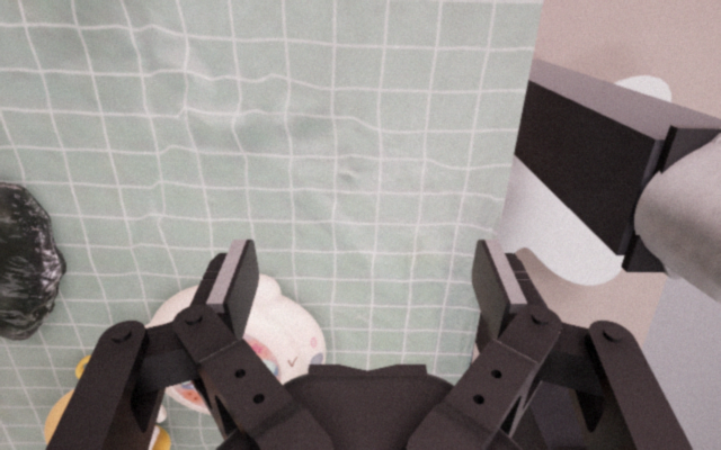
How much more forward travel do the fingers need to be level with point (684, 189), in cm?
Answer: 23.6
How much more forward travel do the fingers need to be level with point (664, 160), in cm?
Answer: 27.0
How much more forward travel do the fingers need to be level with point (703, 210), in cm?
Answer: 20.4
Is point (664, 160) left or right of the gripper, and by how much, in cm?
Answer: 31.2 to the right
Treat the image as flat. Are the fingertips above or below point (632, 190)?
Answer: Below
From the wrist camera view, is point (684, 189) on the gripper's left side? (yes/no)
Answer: No
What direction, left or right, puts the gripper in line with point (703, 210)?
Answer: right
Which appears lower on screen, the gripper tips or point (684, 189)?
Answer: The gripper tips
